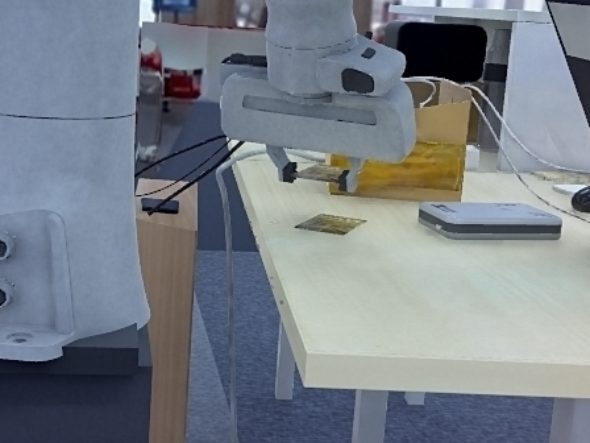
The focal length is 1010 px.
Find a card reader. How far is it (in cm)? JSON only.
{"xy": [441, 216], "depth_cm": 104.2}
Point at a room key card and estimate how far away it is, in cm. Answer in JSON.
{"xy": [325, 170], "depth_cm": 109.1}
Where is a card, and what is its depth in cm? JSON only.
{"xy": [315, 224], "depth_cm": 105.7}
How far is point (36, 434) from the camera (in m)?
0.636
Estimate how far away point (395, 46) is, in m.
1.851
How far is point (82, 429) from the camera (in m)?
0.639
